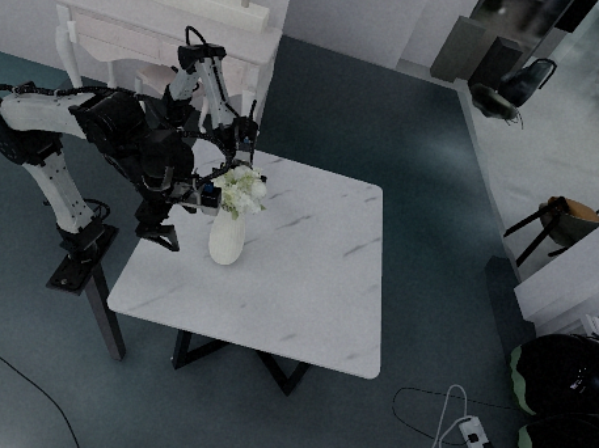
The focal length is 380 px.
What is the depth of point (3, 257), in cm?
168.3
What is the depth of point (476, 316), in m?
2.11
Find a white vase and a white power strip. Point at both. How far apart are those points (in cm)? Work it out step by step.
White vase: at (226, 228), depth ~ 93.8 cm
White power strip: at (473, 425), depth ~ 167.4 cm
Difference in the image plane ~ 133.0 cm
Depth difference = 167.4 - 93.8 = 73.6 cm
Distance = sqrt(difference in the image plane**2 + depth difference**2) = sqrt(133.0**2 + 73.6**2) = 152.0 cm
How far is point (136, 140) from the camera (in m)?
0.57
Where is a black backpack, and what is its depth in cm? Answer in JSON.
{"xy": [570, 376], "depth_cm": 159.3}
